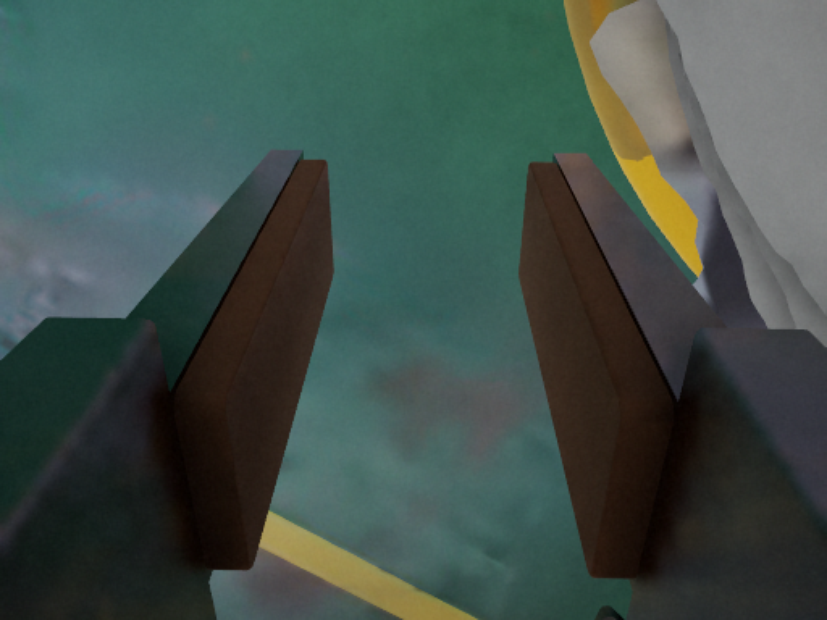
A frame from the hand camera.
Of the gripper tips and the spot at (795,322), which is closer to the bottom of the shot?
the spot at (795,322)
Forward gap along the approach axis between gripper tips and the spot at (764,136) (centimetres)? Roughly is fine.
4 centimetres
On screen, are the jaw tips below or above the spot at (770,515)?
above
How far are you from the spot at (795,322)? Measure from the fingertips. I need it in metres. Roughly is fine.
0.11 metres
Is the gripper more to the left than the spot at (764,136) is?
yes
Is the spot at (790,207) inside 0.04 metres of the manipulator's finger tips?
no
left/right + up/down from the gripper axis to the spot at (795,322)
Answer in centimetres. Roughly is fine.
right 8 centimetres, down 5 centimetres
